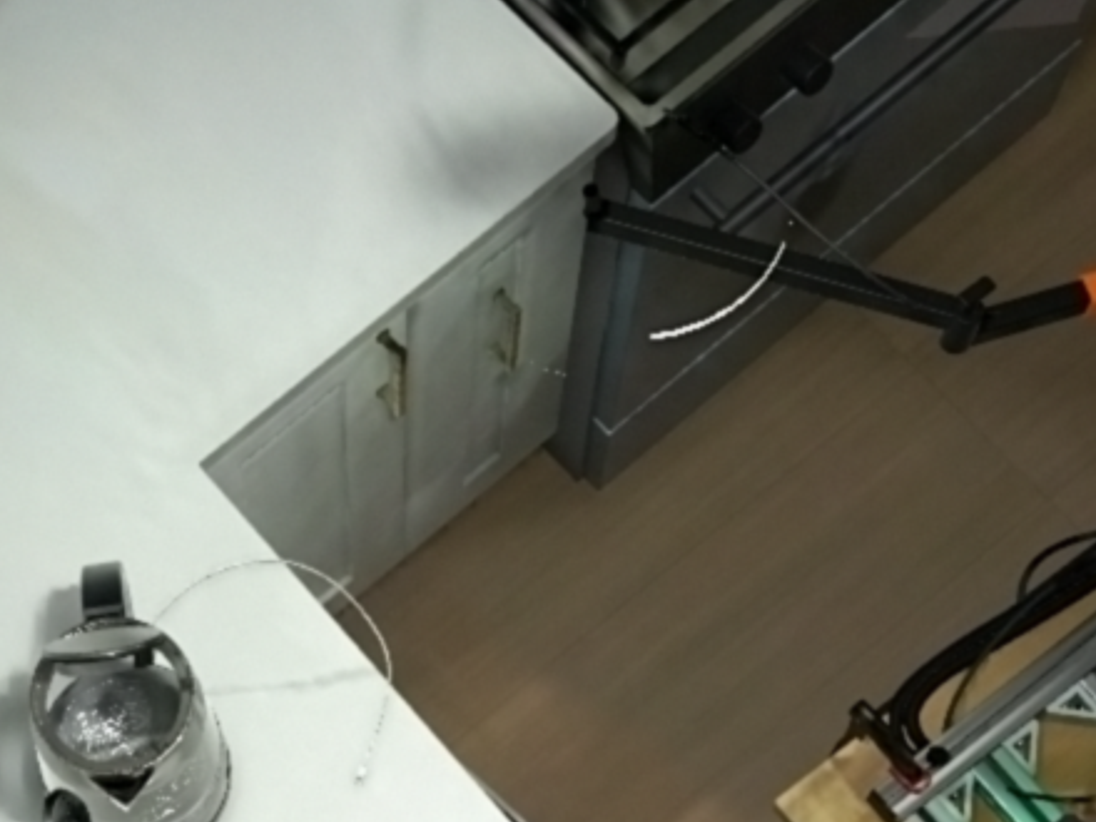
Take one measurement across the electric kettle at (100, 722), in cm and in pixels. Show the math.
Physical size ≈ 13.8 cm
Edges: (37, 752), (196, 677)
Size in the image = √((196 − 37)² + (752 − 677)²) = 176 px
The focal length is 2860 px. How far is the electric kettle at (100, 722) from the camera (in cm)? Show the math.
Distance from the camera = focal length × physical size / size in the image = 2860 × 13.8 / 176 = 224.2 cm
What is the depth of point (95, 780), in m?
2.165
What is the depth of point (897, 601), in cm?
334.9
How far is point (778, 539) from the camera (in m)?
3.386
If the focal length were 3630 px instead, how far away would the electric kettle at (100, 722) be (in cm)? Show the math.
Distance from the camera = focal length × physical size / size in the image = 3630 × 13.8 / 176 = 284.6 cm
